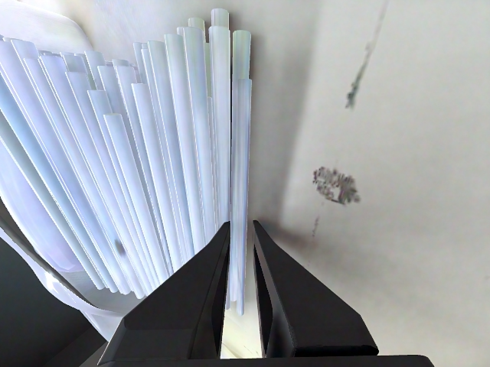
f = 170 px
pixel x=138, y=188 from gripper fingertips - 2.8 inches
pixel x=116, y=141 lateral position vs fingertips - left by 2.6 inches
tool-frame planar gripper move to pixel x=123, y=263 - left by 4.1 inches, down by 2.1 inches
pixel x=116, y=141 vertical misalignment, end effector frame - up by 2.3 inches
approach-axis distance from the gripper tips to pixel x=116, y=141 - 0.2 inches
